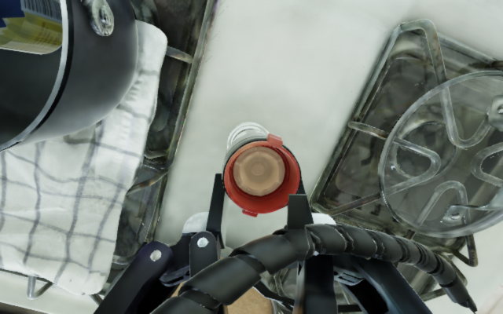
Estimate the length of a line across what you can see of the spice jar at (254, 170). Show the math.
Physical size ≈ 3.8 cm
Edges: (225, 192), (287, 146)
Apparent size = √((287 - 225)² + (192 - 146)²) = 77 px
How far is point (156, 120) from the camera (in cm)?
26.0
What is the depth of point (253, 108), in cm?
23.5
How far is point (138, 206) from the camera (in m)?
0.29
